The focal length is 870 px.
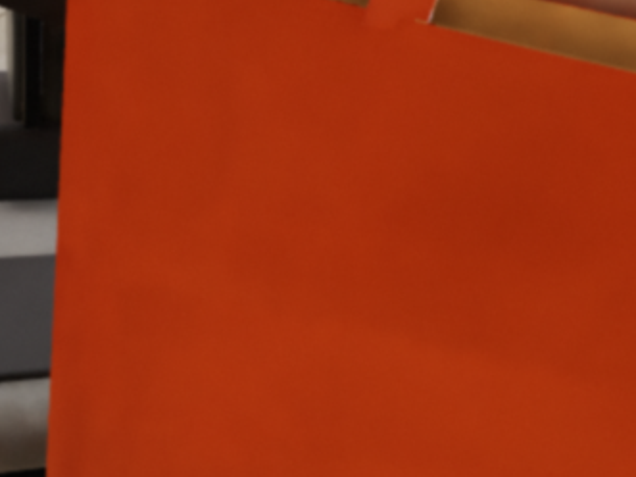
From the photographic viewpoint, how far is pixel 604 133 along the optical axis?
0.169 m

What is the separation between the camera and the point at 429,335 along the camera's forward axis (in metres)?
0.205

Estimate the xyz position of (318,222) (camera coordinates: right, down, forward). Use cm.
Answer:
(0.0, -0.4, 19.1)

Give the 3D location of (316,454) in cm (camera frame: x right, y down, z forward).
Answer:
(-0.1, 5.7, 23.4)

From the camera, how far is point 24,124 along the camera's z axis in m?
0.799

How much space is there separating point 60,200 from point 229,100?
5.2 cm

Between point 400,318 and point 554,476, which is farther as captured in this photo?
point 554,476

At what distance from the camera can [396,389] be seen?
21.6cm

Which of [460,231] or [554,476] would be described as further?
[554,476]

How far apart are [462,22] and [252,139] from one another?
0.166ft

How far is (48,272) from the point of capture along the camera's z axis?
76.8cm

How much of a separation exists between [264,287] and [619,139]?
8.2cm

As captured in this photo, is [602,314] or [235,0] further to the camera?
[602,314]

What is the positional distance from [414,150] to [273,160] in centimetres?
2.9

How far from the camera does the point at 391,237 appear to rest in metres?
0.191

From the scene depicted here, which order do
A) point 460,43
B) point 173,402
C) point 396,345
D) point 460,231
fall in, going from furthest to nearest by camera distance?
1. point 173,402
2. point 396,345
3. point 460,231
4. point 460,43

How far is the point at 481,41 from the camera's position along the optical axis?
16.1cm

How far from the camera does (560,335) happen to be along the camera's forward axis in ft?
0.653

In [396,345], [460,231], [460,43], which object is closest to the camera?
[460,43]

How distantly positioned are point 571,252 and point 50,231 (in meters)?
0.709

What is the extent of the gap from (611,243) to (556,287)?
0.015 m

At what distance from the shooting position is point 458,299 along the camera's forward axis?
0.198 metres

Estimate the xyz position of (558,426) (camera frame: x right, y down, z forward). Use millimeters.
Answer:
(55, 44, 214)
